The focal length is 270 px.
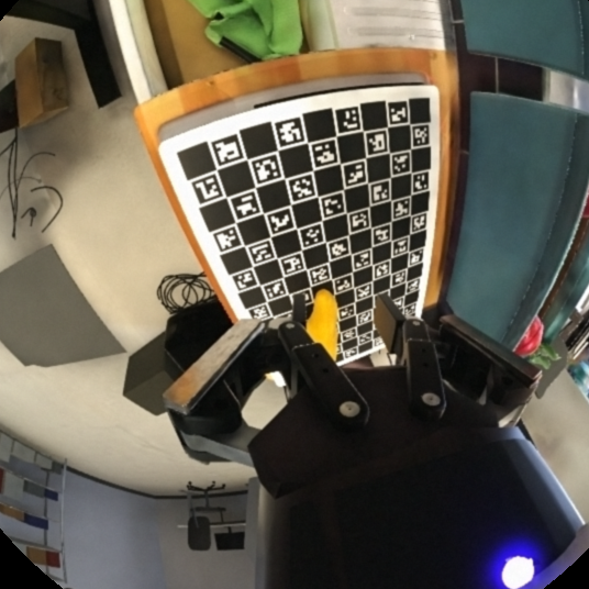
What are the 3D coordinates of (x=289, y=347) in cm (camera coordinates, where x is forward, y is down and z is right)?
(10.8, 2.1, -0.2)

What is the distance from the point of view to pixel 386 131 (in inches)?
6.22

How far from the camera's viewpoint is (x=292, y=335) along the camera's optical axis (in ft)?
0.378

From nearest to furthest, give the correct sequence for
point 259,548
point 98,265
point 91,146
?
point 259,548, point 91,146, point 98,265

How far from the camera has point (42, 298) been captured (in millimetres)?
807

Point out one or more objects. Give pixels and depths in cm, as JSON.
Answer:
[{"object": "cardboard box", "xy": [51, 103], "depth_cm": 36.0}]

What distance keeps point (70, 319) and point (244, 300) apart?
1.169m

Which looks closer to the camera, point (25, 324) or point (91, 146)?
point (91, 146)

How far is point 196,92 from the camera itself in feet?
0.485

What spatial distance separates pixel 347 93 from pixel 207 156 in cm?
9.7

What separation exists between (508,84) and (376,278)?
0.706 feet

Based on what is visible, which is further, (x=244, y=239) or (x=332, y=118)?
(x=244, y=239)

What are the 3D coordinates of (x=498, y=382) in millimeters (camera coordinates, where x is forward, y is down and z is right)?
(78, 34, 75)

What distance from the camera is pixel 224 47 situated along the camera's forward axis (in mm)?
176

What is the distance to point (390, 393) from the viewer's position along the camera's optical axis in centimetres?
8.4

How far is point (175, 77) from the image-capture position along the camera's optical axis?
0.186 meters

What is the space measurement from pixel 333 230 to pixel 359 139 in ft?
0.237

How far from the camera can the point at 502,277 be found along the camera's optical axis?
0.576ft
